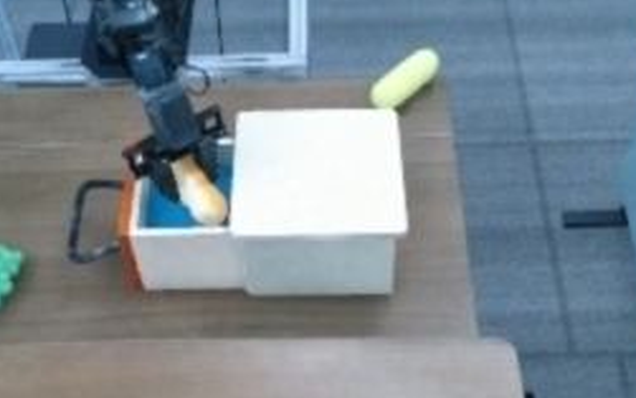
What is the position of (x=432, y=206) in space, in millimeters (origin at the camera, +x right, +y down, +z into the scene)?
(116, 8, 1026)

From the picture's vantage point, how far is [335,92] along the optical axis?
1135 millimetres

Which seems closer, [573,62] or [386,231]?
[386,231]

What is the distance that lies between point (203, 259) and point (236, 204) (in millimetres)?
70

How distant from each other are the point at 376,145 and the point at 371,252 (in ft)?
0.336

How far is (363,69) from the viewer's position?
2.208 metres

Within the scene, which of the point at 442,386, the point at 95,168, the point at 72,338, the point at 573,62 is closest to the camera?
the point at 442,386

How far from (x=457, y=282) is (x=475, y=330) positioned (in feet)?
0.184

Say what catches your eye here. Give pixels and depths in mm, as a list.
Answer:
- yellow toy corn [411, 74]: 1106 mm
- white drawer box [345, 199]: 897 mm
- elongated toy food [203, 193]: 907 mm

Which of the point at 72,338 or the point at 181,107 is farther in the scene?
the point at 72,338

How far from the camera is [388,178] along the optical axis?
35.86 inches

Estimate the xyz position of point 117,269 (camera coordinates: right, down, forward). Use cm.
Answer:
(-19.6, 7.0, 98.3)

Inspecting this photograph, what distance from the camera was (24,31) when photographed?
7.588ft

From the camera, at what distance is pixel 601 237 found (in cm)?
190.2

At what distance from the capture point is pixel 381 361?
764mm

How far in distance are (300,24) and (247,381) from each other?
0.614m

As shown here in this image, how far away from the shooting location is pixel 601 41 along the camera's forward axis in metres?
2.248

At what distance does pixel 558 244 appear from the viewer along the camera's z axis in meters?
1.892
